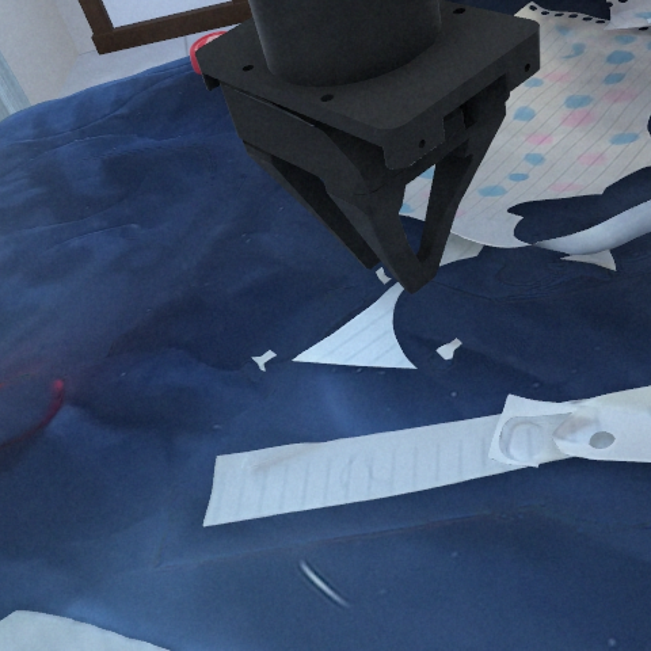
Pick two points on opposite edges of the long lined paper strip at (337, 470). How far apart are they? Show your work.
Real size ≈ 10.0 cm
Opposite edges: (211, 491), (490, 446)
Size in the image = √((490 − 211)² + (491 − 446)²) = 283 px
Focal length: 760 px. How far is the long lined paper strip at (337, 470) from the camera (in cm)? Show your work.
Depth = focal length × real size / size in the image = 760 × 10.0 / 283 = 26.9 cm
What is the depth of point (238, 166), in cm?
42.5
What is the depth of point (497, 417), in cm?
26.5
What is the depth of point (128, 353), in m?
0.34
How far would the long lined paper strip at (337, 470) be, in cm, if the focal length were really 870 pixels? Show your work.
Depth = focal length × real size / size in the image = 870 × 10.0 / 283 = 30.7 cm
